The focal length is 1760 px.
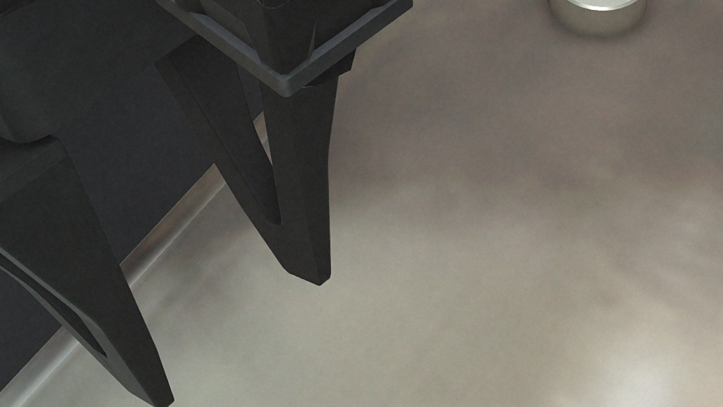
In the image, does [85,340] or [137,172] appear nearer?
[85,340]

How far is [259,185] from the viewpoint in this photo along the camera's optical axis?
14.38 inches

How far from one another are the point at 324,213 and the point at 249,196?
0.070 ft

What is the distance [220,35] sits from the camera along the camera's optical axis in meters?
0.246

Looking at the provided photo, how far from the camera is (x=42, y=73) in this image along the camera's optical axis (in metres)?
0.289

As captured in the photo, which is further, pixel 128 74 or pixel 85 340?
pixel 85 340

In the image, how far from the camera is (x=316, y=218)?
352 mm

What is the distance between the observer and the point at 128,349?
13.02 inches

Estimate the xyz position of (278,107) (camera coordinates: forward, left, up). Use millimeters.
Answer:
(333, 16, 18)

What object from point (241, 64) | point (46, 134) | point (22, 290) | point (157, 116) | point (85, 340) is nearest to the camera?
point (241, 64)

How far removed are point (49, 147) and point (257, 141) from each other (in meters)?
0.080

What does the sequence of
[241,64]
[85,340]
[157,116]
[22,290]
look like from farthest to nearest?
[157,116] → [22,290] → [85,340] → [241,64]

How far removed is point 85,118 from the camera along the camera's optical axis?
1117 mm

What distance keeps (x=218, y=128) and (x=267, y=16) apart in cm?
13.3

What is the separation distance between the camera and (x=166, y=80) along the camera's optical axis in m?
0.368

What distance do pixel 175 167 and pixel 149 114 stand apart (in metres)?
0.047

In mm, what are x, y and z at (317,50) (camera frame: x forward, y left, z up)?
(243, 6, 21)

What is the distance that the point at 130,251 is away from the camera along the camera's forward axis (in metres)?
1.056

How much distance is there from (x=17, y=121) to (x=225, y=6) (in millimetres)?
66

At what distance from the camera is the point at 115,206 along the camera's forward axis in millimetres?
1076

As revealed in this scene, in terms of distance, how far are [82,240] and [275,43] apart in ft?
0.283

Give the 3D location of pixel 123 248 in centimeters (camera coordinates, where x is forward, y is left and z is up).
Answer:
(105.7, 14.3, -2.7)

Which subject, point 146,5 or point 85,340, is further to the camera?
point 85,340
